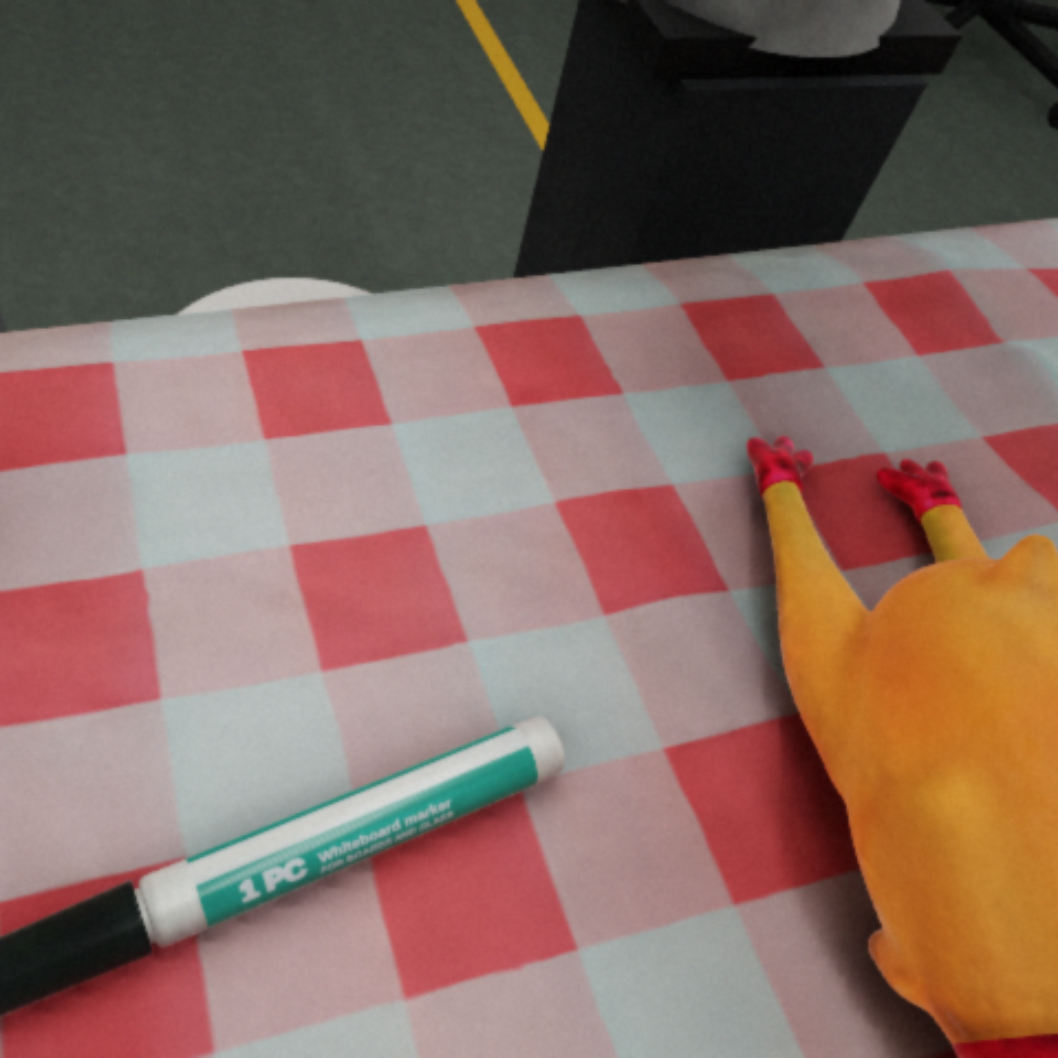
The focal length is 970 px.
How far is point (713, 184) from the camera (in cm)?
52.5
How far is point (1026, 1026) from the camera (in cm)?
18.5
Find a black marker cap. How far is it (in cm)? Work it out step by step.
Pixel: (9, 981)
Edge pixels: (16, 930), (45, 998)
Apparent size = √((45 - 16)² + (998 - 930)²) = 74 px
Real size ≈ 1.5 cm
Depth = focal length · real size / apparent size = 970 · 1.5 / 74 = 19.7 cm
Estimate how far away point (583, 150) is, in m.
0.592
